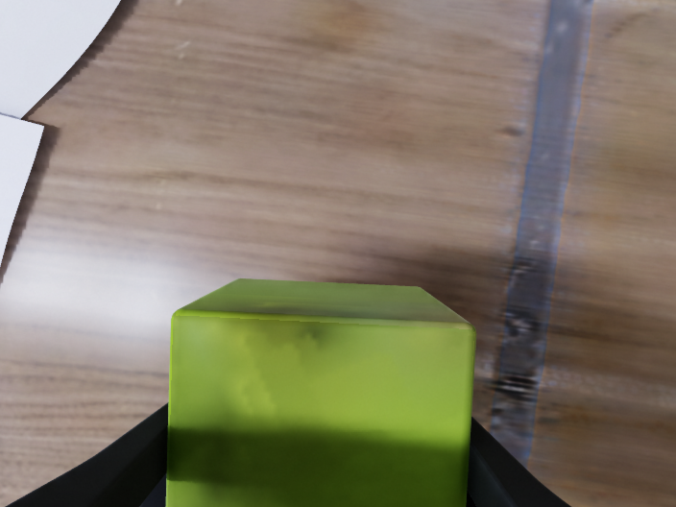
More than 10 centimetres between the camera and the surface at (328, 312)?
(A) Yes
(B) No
(B) No
